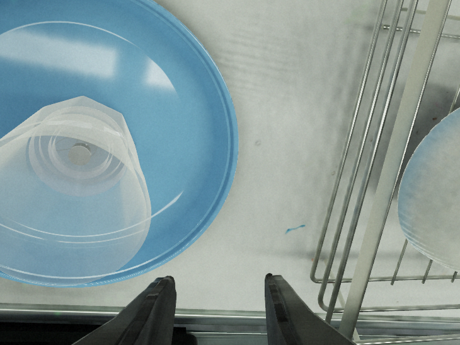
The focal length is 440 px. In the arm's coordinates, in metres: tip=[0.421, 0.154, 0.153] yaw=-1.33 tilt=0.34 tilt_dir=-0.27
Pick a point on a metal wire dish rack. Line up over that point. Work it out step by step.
Metal wire dish rack: pixel (411, 93)
Where the gripper would land: (185, 110)
Gap right in the image ≈ 0.095 m
Gap up in the image ≈ 0.034 m
Image right, in the arm's axes = (cos(yaw), sin(yaw)) = (cos(-1.33), sin(-1.33)) = (0.238, -0.971)
Image up, in the arm's axes = (-sin(yaw), cos(yaw)) = (0.971, 0.238)
Move = gap right * image right + gap up * image up = 0.095 * (0.238, -0.971) + 0.034 * (0.971, 0.238) = (0.056, -0.084) m
Target = tip + move = (0.421, 0.154) + (0.056, -0.084) = (0.477, 0.070) m
Distance to move = sqrt(0.056^2 + (-0.084)^2) = 0.101 m
Lined up before the move (within 0.02 m)? 0.101 >= 0.02, so no
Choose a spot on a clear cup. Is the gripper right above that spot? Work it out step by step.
Clear cup: pixel (67, 194)
Where the gripper would land: (185, 110)
Gap right in the image ≈ -0.075 m
Gap up in the image ≈ -0.040 m
Image right, in the arm's axes = (cos(yaw), sin(yaw)) = (cos(-1.33), sin(-1.33)) = (0.238, -0.971)
Image up, in the arm's axes = (-sin(yaw), cos(yaw)) = (0.971, 0.238)
Move = gap right * image right + gap up * image up = -0.075 * (0.238, -0.971) + (-0.040) * (0.971, 0.238) = (-0.057, 0.063) m
Target = tip + move = (0.421, 0.154) + (-0.057, 0.063) = (0.364, 0.217) m
Distance to move = sqrt((-0.057)^2 + 0.063^2) = 0.085 m
Lined up (within 0.02 m)? 0.085 >= 0.02, so no
